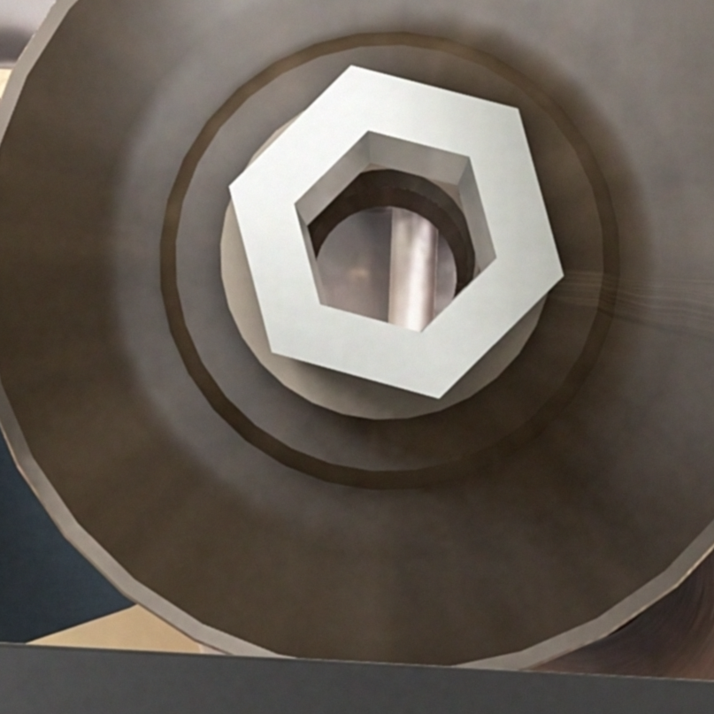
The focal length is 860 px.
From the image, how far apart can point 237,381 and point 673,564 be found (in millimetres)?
40

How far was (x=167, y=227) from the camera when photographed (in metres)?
0.078

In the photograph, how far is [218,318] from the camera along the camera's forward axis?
76 millimetres

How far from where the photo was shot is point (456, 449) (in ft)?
0.249

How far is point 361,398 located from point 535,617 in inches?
0.95

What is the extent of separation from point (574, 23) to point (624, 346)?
3.0 centimetres

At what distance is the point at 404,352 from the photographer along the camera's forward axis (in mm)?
62

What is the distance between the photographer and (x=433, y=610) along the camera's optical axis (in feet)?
0.249

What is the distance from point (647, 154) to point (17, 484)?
1.016 m

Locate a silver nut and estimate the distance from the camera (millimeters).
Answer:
(293, 295), 62 millimeters

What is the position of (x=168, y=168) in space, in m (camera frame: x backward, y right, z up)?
(-0.079, -0.017, 0.017)

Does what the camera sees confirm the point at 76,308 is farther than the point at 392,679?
Yes

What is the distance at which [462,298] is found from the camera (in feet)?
0.202

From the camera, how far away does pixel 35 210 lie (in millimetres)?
77

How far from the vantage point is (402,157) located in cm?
6.8

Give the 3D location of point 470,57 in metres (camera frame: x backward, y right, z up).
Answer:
(-0.076, 0.010, 0.027)
